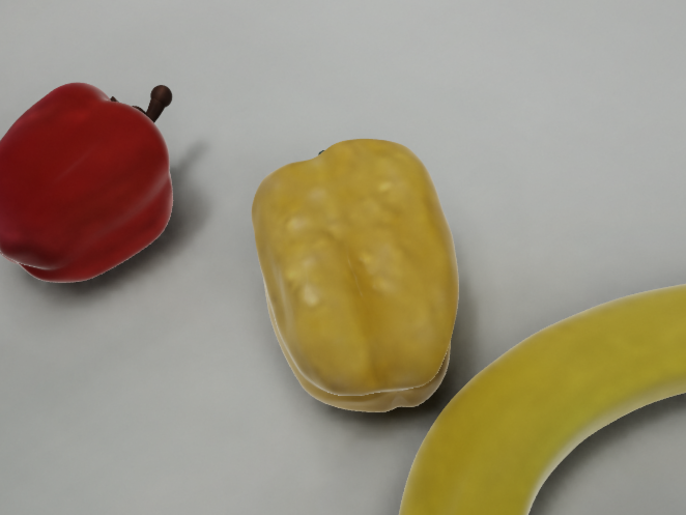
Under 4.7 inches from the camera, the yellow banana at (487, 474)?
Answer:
no
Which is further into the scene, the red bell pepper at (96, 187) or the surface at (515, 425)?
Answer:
red bell pepper at (96, 187)
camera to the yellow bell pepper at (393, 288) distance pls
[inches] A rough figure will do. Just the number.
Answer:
9
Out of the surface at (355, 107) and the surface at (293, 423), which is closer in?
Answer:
surface at (293, 423)
